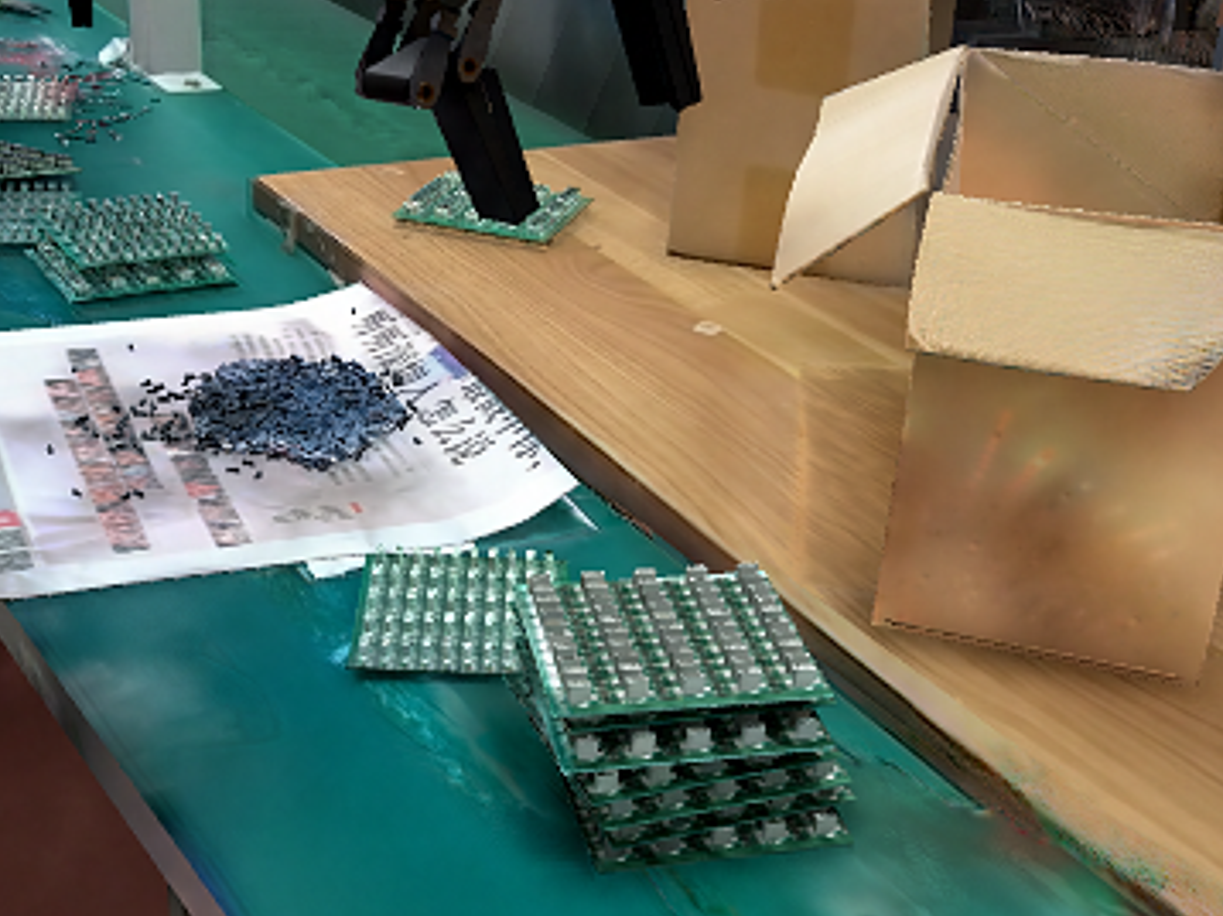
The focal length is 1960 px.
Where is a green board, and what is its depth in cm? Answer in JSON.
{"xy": [93, 278], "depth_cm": 103.0}
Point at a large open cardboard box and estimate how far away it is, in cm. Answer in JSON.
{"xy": [1009, 493], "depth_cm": 69.9}
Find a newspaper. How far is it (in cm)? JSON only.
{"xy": [22, 408], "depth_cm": 89.2}
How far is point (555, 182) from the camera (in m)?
1.17
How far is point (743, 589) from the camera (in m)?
0.67
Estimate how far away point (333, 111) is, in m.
1.93
